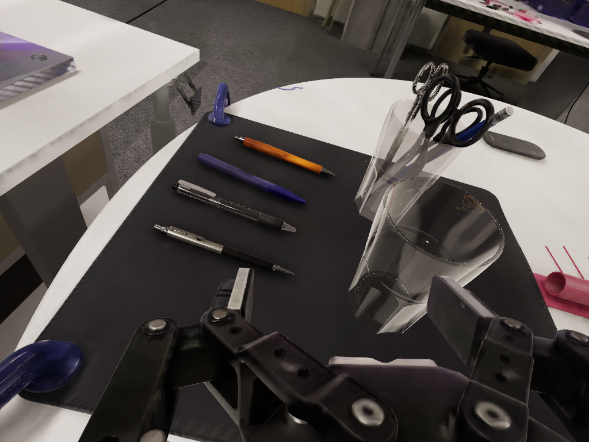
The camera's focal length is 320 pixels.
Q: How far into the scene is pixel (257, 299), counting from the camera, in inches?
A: 10.6in
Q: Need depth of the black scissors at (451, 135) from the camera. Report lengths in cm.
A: 27.1cm
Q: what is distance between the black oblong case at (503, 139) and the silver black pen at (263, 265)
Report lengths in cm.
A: 54.4cm
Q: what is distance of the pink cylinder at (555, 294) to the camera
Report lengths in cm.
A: 34.2cm
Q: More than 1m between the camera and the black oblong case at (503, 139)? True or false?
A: false
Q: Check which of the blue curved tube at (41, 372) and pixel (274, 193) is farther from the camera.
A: pixel (274, 193)
